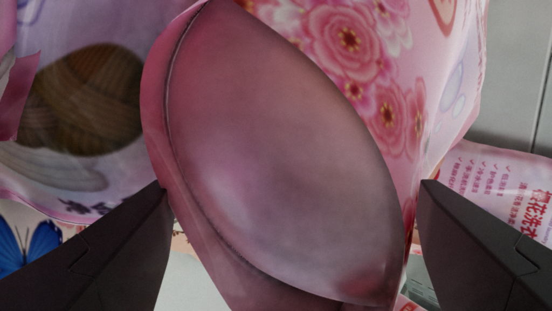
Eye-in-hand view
<question>the point at x=366, y=264 vs the point at x=141, y=165, which is further away</question>
<answer>the point at x=141, y=165</answer>
<question>closest to cam between the point at x=289, y=80 and the point at x=80, y=301?</question>
<answer>the point at x=80, y=301</answer>
<question>Which of the point at x=228, y=1 and the point at x=519, y=217 is at the greater distance from the camera?</question>
<answer>the point at x=519, y=217</answer>
<question>What's the depth of the point at x=489, y=275 in this frame?</question>
<answer>0.119 metres</answer>
<question>How far is the point at x=228, y=1 located from the point at x=80, y=301?</question>
<answer>0.065 metres</answer>
